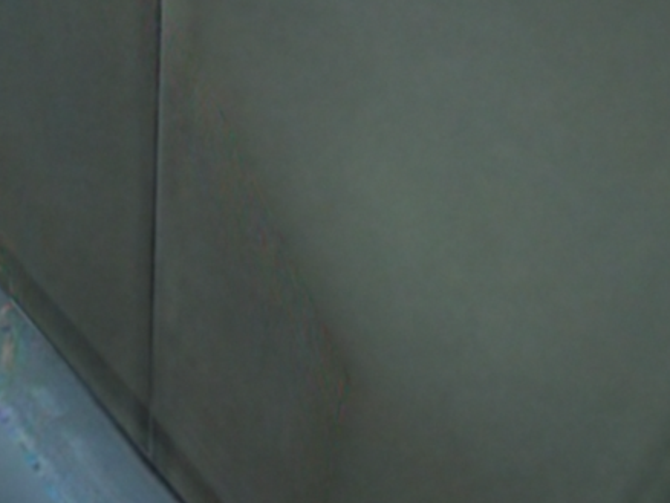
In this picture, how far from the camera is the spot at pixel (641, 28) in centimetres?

48cm

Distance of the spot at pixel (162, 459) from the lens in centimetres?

112cm

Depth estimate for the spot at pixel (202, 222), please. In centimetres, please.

84cm

